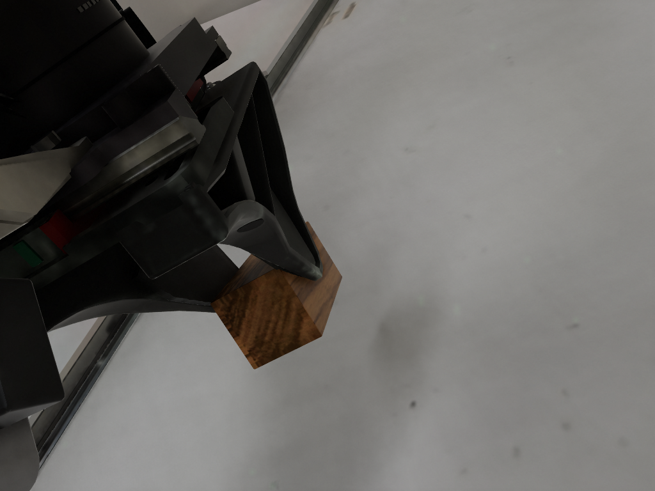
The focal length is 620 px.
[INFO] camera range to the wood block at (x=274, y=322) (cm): 21
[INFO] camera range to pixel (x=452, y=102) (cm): 40
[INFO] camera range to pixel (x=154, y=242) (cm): 12
